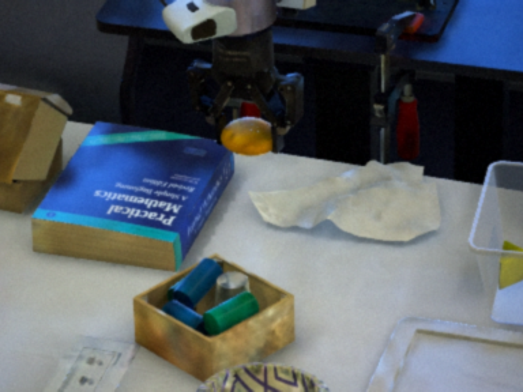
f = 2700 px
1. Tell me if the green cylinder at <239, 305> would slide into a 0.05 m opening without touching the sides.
Yes
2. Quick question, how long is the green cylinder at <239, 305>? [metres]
About 0.07 m
